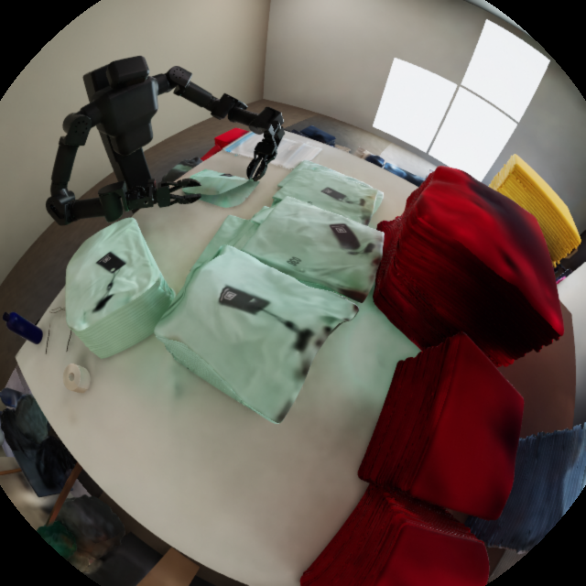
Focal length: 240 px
the dark blue bottle @ (27,329) ↔ the surface at (81,388) distance (cm): 33.0
the dark blue bottle @ (27,329) distance to camera (cm): 45.8
camera depth of the surface at (81,388) (cm): 47.1
camera-to-surface at (468,494) distance (cm): 27.5
the surface at (451,212) / the surface at (503,278) distance (cm): 16.4
distance camera to the surface at (503,278) (cm): 32.6
the surface at (388,524) depth (from camera) (cm): 27.9
the surface at (451,212) depth (cm): 38.9
